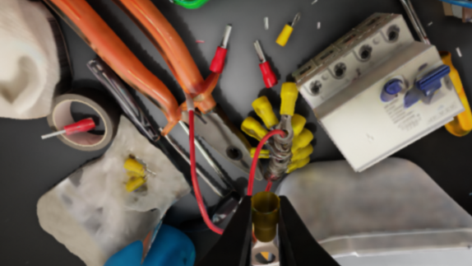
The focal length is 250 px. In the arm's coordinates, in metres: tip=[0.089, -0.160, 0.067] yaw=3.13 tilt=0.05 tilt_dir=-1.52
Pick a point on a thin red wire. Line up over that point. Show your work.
Thin red wire: at (283, 146)
Spot straight below the gripper: (264, 111)
Offset right in the picture ≈ 0.015 m
Offset up in the picture ≈ -0.025 m
Picture right, in the arm's axes = (cos(yaw), sin(yaw)) = (cos(3.13), sin(3.13)) = (-1.000, 0.012)
Picture up, in the arm's axes = (-sin(yaw), cos(yaw)) = (-0.012, -1.000)
Move = offset right × picture right + offset up × picture up = 0.015 × (-1.000, 0.012) + (-0.025) × (-0.012, -1.000) = (-0.015, 0.025) m
Goal = tip + move = (0.089, -0.160) + (-0.015, 0.025) = (0.074, -0.135) m
Length of the move = √((-0.015)² + 0.025²) = 0.029 m
Lined up to begin with (within 0.02 m)? 0.029 ≥ 0.02, so no
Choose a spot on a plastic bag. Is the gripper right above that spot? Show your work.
Plastic bag: at (138, 170)
Spot straight below the gripper: (264, 111)
Offset right in the picture ≈ -0.112 m
Offset up in the picture ≈ -0.056 m
Picture right, in the arm's axes = (cos(yaw), sin(yaw)) = (cos(3.13), sin(3.13)) = (-1.000, 0.012)
Picture up, in the arm's axes = (-sin(yaw), cos(yaw)) = (-0.012, -1.000)
Move = offset right × picture right + offset up × picture up = -0.112 × (-1.000, 0.012) + (-0.056) × (-0.012, -1.000) = (0.113, 0.055) m
Goal = tip + move = (0.089, -0.160) + (0.113, 0.055) = (0.202, -0.105) m
Length of the move = √(0.113² + 0.055²) = 0.126 m
Lined up (within 0.02 m)? 0.126 ≥ 0.02, so no
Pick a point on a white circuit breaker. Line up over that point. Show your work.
White circuit breaker: at (373, 105)
Spot straight below the gripper: (264, 111)
Offset right in the picture ≈ 0.065 m
Offset up in the picture ≈ 0.024 m
Picture right, in the arm's axes = (cos(yaw), sin(yaw)) = (cos(3.13), sin(3.13)) = (-1.000, 0.012)
Picture up, in the arm's axes = (-sin(yaw), cos(yaw)) = (-0.012, -1.000)
Move = offset right × picture right + offset up × picture up = 0.065 × (-1.000, 0.012) + 0.024 × (-0.012, -1.000) = (-0.065, -0.023) m
Goal = tip + move = (0.089, -0.160) + (-0.065, -0.023) = (0.024, -0.183) m
Length of the move = √((-0.065)² + (-0.023)²) = 0.069 m
Lined up to begin with (within 0.02 m)? 0.069 ≥ 0.02, so no
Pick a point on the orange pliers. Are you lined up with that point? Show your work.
Orange pliers: at (141, 15)
Spot straight below the gripper: (264, 111)
Offset right in the picture ≈ -0.085 m
Offset up in the picture ≈ 0.071 m
Picture right, in the arm's axes = (cos(yaw), sin(yaw)) = (cos(3.13), sin(3.13)) = (-1.000, 0.012)
Picture up, in the arm's axes = (-sin(yaw), cos(yaw)) = (-0.012, -1.000)
Move = offset right × picture right + offset up × picture up = -0.085 × (-1.000, 0.012) + 0.071 × (-0.012, -1.000) = (0.084, -0.072) m
Goal = tip + move = (0.089, -0.160) + (0.084, -0.072) = (0.173, -0.232) m
Length of the move = √(0.084² + (-0.072)²) = 0.111 m
Lined up (within 0.02 m)? 0.111 ≥ 0.02, so no
